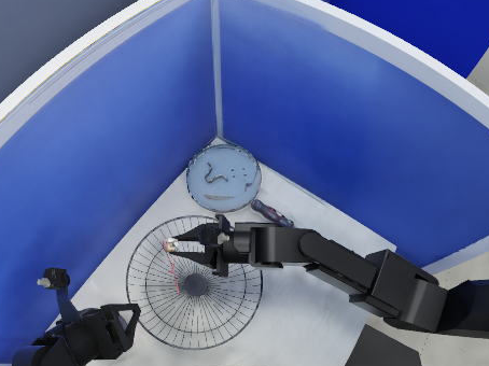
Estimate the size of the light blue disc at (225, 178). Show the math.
True span ≈ 20.1 cm
Edge pixels: (185, 178), (261, 178)
Apparent span = 261 - 185 = 76 px
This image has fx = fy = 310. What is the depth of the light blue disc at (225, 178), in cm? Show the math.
Distance = focal length * true span / apparent span = 310 * 20.1 / 76 = 82.0 cm
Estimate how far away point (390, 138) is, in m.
0.508
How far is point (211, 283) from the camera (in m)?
0.697
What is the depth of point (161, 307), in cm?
67.3
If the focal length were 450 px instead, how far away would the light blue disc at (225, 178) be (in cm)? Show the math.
Distance = focal length * true span / apparent span = 450 * 20.1 / 76 = 119.0 cm
